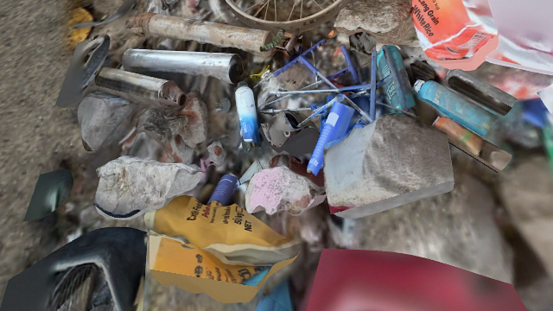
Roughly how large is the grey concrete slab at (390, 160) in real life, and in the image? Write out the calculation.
Physical size ≈ 30.0 cm
Opposite edges: (324, 180), (448, 143)
Size in pixels = sqrt((448 - 324)^2 + (180 - 143)^2) = 129 px
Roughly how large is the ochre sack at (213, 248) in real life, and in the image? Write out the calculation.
Physical size ≈ 34.8 cm
Opposite edges: (146, 229), (281, 268)
Size in pixels = sqrt((281 - 146)^2 + (268 - 229)^2) = 141 px
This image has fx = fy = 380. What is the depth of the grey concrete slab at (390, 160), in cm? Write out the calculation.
Depth = focal length * physical size / size in pixels = 380 * 30.0 / 129 = 88.4 cm
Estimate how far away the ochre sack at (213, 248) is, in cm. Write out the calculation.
Depth = focal length * physical size / size in pixels = 380 * 34.8 / 141 = 93.8 cm
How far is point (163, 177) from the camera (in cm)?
102.4
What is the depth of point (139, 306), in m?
0.951
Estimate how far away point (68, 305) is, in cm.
98.2
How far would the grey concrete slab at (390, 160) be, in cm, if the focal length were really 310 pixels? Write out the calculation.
Depth = focal length * physical size / size in pixels = 310 * 30.0 / 129 = 72.1 cm
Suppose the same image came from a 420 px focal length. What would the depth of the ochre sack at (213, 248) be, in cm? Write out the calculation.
Depth = focal length * physical size / size in pixels = 420 * 34.8 / 141 = 103.7 cm
